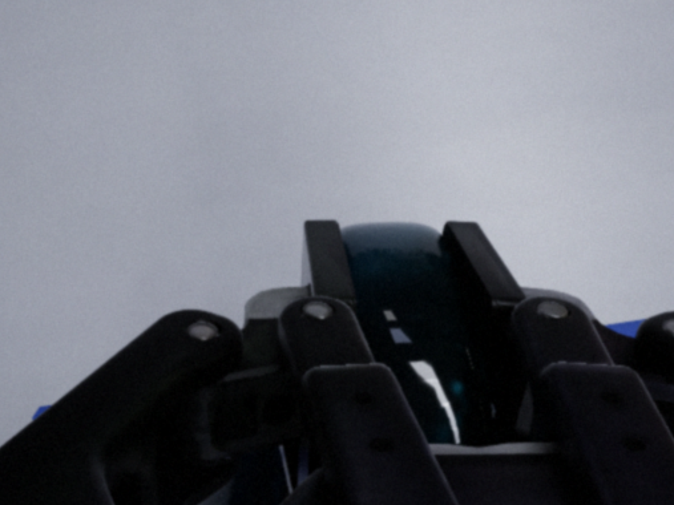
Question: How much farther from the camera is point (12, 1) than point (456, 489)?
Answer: Roughly 26.3 centimeters farther from the camera.

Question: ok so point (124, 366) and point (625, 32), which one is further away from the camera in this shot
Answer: Probably point (625, 32).

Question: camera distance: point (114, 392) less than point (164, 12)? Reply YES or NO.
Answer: YES

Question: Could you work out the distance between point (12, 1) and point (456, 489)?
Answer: It's about 34.0 centimeters.

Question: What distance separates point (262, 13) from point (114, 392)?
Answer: That's roughly 28.5 centimeters.

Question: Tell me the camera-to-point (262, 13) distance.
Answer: About 35.8 centimeters.

